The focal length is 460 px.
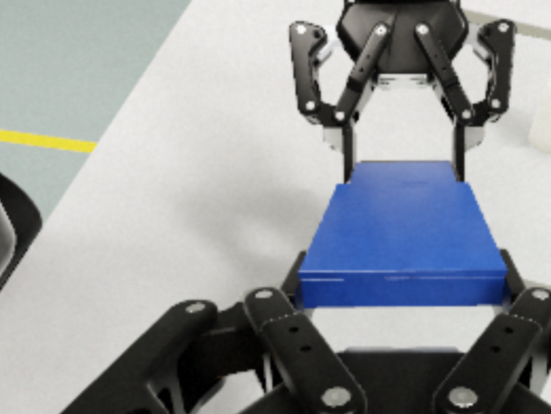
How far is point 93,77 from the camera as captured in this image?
6.117 ft

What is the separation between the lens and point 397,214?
197 mm

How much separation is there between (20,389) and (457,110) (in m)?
0.342

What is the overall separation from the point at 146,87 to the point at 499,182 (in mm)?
420

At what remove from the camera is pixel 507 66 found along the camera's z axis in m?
0.254

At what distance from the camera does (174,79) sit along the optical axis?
1.984 ft

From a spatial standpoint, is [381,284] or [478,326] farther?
[478,326]

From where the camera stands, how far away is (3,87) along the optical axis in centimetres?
181.1

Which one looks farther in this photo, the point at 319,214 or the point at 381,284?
the point at 319,214

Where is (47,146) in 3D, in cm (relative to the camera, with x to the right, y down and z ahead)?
(-62.6, -17.9, 162.8)

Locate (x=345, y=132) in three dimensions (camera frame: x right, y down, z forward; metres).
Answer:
(0.046, -0.046, 0.283)

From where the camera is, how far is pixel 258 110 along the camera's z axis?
570 mm

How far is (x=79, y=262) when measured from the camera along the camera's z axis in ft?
1.431

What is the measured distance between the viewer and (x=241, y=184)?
1.615ft

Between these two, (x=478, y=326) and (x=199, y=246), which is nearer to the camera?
(x=478, y=326)

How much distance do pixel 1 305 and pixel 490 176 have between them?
1.525 ft

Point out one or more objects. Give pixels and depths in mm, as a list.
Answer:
- slide cover (370, 216): 199 mm

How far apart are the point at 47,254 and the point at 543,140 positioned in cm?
52.6
